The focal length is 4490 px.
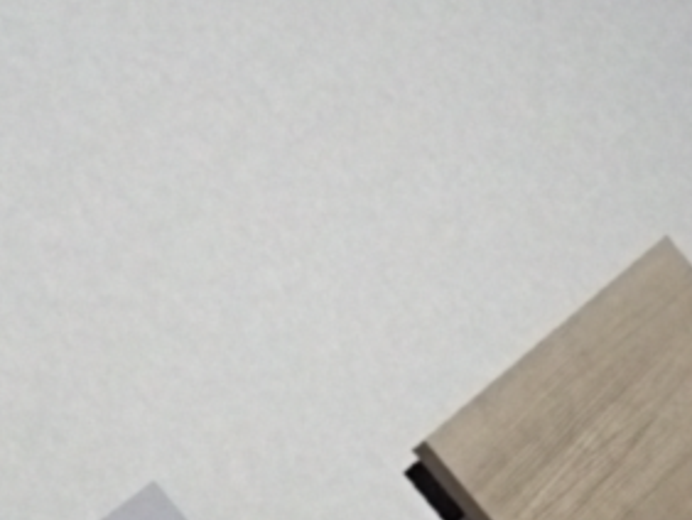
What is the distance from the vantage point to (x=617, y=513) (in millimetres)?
3850

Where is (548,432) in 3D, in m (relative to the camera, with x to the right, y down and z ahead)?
(0.174, 0.149, 3.853)

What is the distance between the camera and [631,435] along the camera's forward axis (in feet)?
12.984

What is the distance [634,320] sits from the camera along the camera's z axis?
13.450 feet

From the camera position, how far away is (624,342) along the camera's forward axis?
4.059m

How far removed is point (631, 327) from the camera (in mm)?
4087

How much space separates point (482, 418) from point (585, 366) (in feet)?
0.708

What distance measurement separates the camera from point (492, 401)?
3817 mm

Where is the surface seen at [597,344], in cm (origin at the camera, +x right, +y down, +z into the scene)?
(22.5, 7.6, 401.8)

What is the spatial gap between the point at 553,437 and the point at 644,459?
0.127 meters

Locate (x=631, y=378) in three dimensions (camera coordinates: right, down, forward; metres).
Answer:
(0.256, 0.107, 4.024)

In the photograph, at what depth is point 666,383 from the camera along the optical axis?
4.066 meters

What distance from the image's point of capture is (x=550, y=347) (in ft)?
12.969

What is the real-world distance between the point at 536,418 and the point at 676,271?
41.8 cm

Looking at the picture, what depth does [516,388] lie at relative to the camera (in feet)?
12.669
